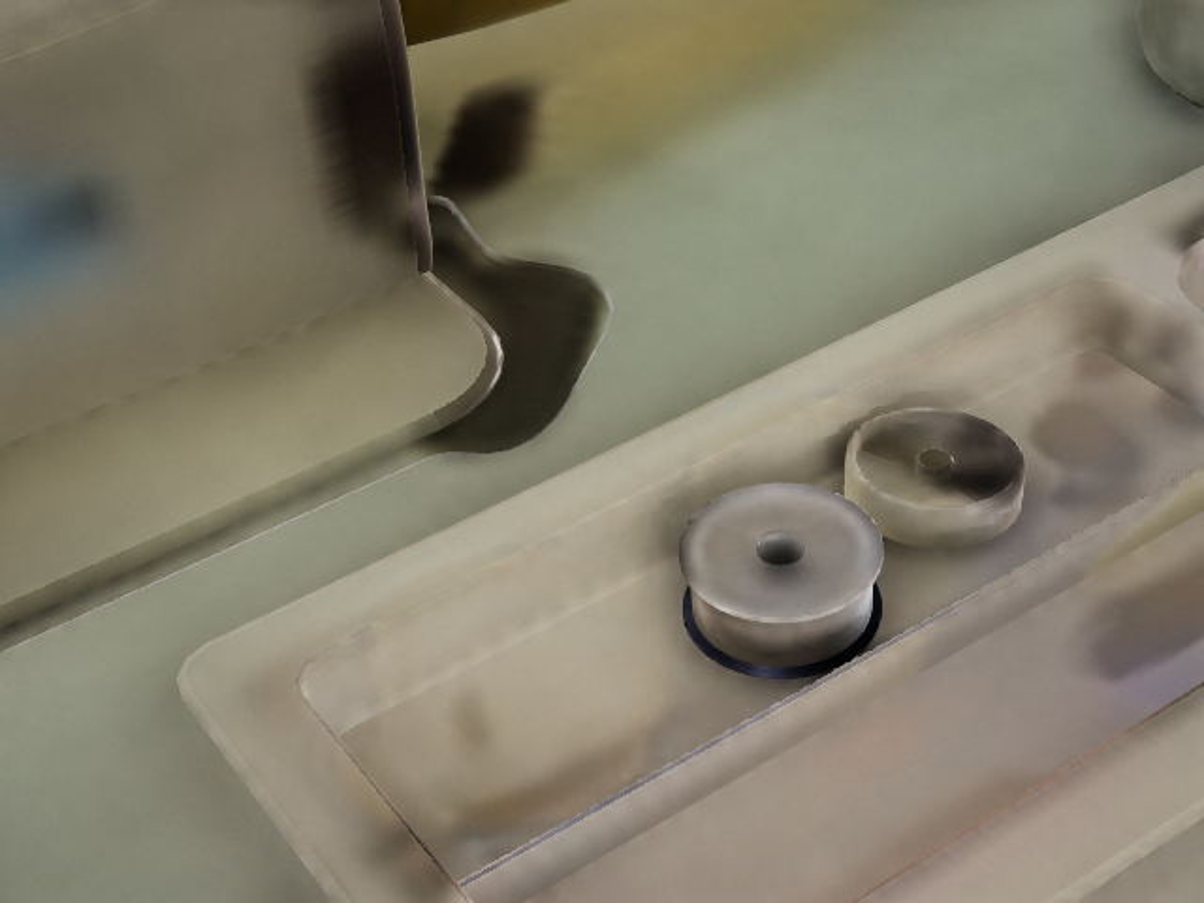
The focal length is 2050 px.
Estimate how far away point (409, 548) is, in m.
0.261
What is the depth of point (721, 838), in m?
0.235
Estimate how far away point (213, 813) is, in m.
0.229
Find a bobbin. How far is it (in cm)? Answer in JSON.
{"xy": [764, 606], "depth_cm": 24.8}
